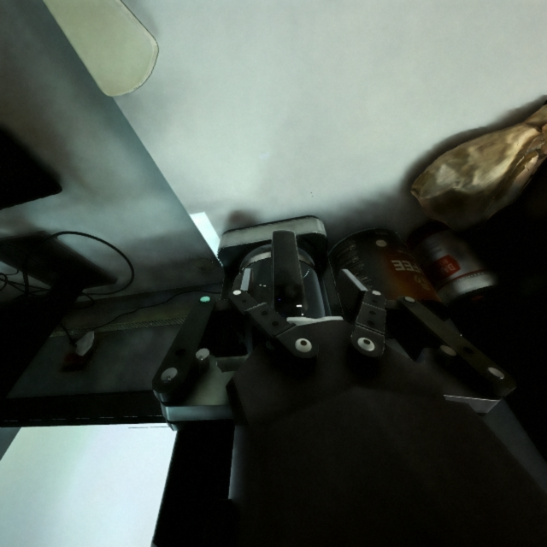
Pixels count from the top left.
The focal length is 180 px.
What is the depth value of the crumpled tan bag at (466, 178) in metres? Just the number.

0.23

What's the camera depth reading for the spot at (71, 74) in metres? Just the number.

0.27

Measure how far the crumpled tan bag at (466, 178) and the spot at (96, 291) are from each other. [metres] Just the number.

1.11

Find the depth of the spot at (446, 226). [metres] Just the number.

0.32

